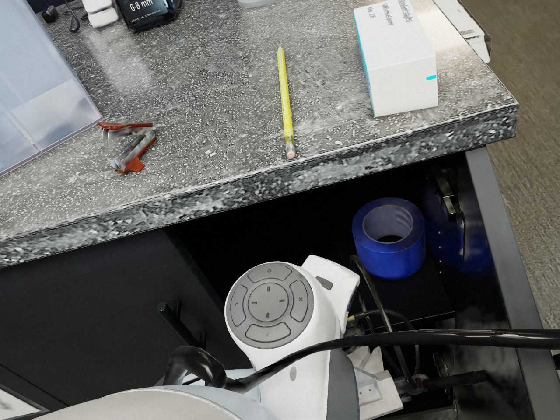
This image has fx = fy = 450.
camera to the blue tape roll located at (413, 229) distance pls
Measure in millimetres. Answer: It's 669 mm away.
What's the length of the vector from the yellow pencil located at (280, 55) to the blue tape roll located at (413, 229) (millimetres)? Answer: About 332 mm.
Depth to the white box located at (397, 48), please. Measure in millimetres. Answer: Maybe 362 mm.
